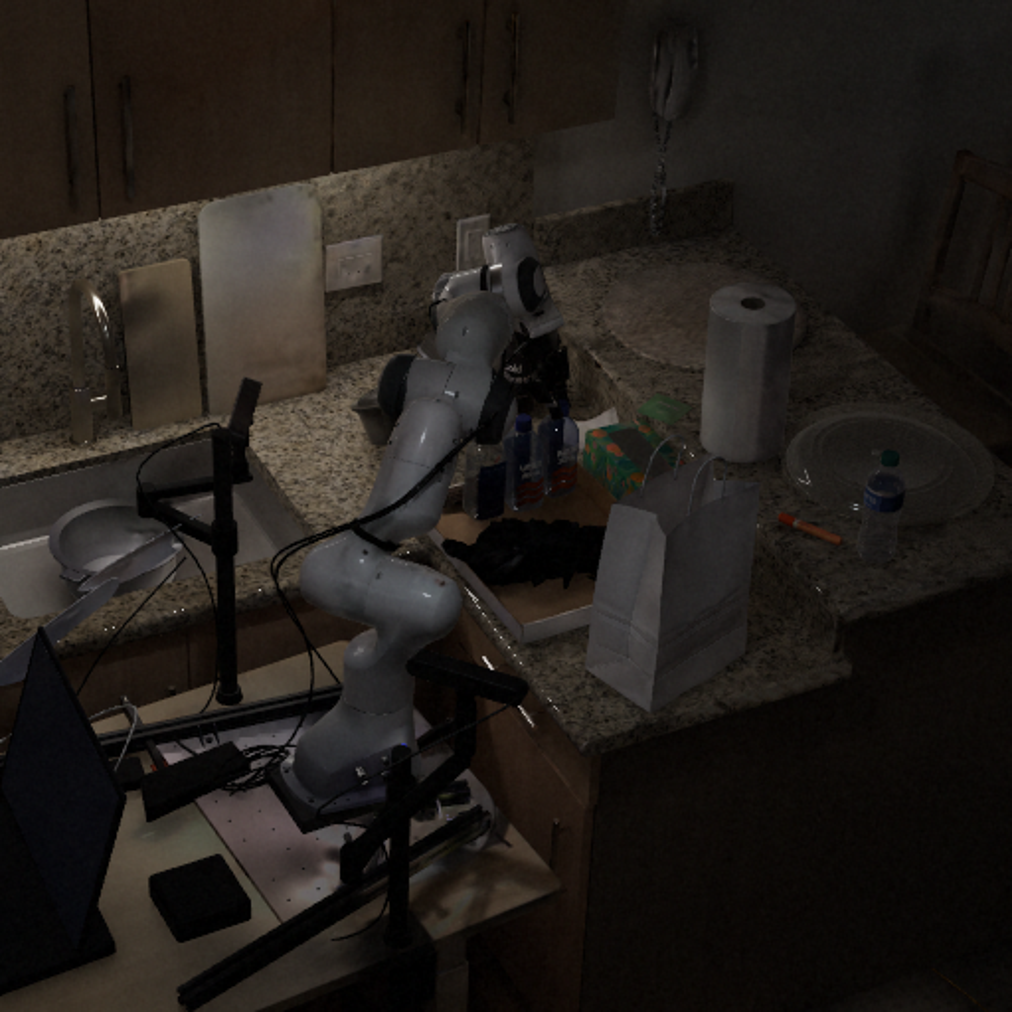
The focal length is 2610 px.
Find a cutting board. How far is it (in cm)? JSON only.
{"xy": [281, 257], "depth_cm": 474.7}
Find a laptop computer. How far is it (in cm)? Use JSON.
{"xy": [52, 730], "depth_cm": 386.3}
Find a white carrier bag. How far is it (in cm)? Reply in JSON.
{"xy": [649, 627], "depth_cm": 408.9}
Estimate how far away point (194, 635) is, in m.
4.403
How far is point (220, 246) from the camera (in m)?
4.681
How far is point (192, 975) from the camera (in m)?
3.763
